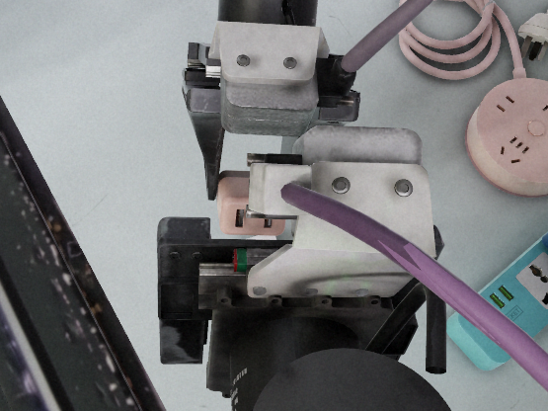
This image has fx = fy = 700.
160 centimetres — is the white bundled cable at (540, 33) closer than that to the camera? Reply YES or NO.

YES

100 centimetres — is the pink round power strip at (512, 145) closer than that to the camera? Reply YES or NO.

YES

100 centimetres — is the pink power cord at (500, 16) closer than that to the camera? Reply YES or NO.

YES

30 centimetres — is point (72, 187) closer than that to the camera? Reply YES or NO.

NO

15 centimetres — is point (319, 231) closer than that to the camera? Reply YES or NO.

NO

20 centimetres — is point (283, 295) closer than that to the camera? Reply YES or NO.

NO

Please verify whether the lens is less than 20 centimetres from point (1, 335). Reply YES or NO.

NO

